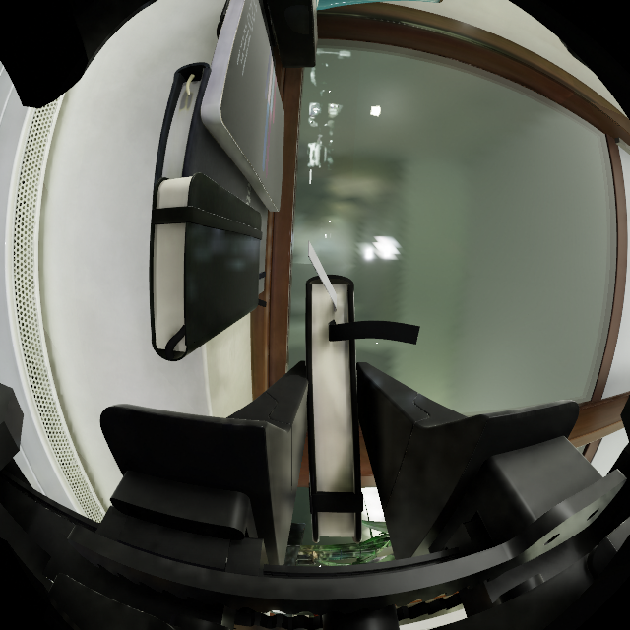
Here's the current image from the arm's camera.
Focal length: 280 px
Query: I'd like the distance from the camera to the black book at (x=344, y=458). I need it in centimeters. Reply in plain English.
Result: The black book at (x=344, y=458) sits 8.1cm from the camera.
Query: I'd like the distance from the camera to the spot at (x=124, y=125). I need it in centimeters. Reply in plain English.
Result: The spot at (x=124, y=125) sits 15.5cm from the camera.
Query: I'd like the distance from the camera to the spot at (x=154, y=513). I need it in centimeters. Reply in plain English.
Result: The spot at (x=154, y=513) sits 3.1cm from the camera.
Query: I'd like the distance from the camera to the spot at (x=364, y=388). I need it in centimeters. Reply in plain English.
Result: The spot at (x=364, y=388) sits 9.1cm from the camera.
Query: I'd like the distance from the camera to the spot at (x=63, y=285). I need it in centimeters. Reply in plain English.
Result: The spot at (x=63, y=285) sits 18.2cm from the camera.
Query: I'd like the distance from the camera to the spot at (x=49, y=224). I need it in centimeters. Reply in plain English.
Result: The spot at (x=49, y=224) sits 17.1cm from the camera.
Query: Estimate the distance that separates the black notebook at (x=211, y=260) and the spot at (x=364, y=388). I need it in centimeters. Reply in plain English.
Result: The real-world distance between the black notebook at (x=211, y=260) and the spot at (x=364, y=388) is approximately 7.6cm.
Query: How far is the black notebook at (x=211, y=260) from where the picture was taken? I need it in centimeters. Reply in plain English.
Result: The black notebook at (x=211, y=260) lies at roughly 10.6cm from the camera.
